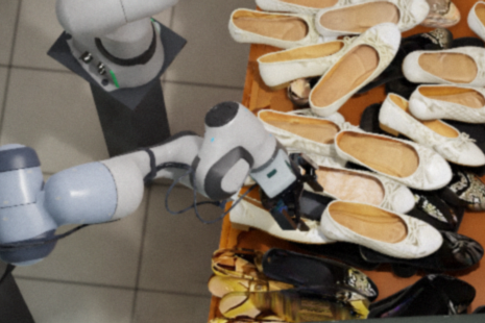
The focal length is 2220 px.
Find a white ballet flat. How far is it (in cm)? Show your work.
Location: (357, 55)
Edge pixels: (313, 110), (398, 26)
Size in pixels = sqrt((398 - 313)^2 + (110 - 26)^2) = 120 px
Physical size ≈ 25.2 cm
Distance = focal length * physical size / size in pixels = 2220 * 25.2 / 120 = 466.2 cm
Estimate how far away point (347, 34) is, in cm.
467.4
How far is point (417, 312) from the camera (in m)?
4.439
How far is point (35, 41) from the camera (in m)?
5.564
